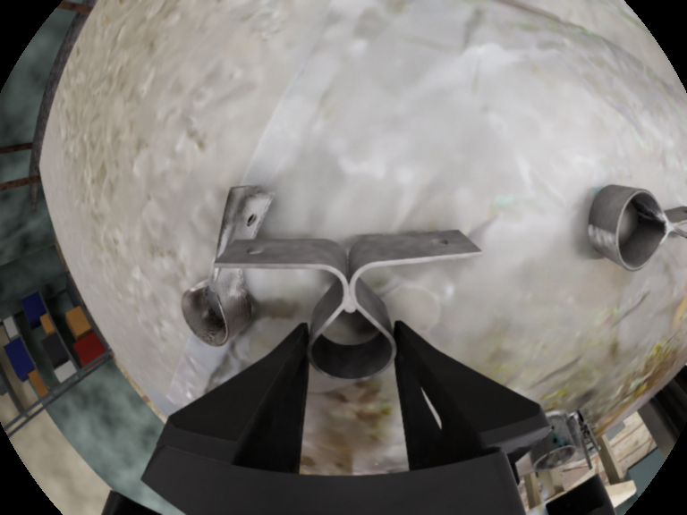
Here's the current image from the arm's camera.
Seen from the wrist camera, the grey metal loop fitting @ x=230, y=300 is offset from the fingertips by 0.06 m to the left.
Ignoring sideways offset, the grey metal loop fitting @ x=230, y=300 is ahead of the fingertips along the gripper's axis by 0.02 m.
